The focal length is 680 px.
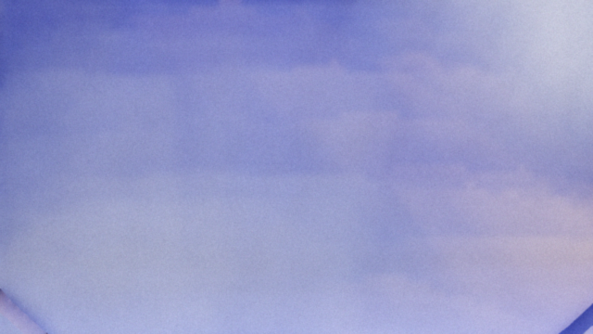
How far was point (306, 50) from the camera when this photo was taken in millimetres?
54

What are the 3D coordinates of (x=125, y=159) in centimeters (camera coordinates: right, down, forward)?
(-1.4, -0.1, 5.8)

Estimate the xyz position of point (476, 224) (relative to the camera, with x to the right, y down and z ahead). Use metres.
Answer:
(0.016, 0.005, 0.061)

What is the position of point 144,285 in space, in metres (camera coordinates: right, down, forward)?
(-0.014, 0.011, 0.064)

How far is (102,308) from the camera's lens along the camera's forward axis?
0.217 feet

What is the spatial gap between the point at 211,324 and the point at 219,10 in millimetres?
31

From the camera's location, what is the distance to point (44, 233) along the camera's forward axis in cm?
6.2

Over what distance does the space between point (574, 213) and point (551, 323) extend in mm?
13

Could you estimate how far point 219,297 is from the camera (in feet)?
0.213

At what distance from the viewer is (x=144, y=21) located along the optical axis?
53 millimetres

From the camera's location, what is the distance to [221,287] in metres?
0.064

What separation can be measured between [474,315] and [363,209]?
17mm

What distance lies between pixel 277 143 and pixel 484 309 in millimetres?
27

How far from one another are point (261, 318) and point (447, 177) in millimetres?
23

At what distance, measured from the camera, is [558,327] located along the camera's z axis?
0.224 feet

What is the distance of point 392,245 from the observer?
0.062m

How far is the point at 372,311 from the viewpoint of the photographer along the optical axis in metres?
0.066
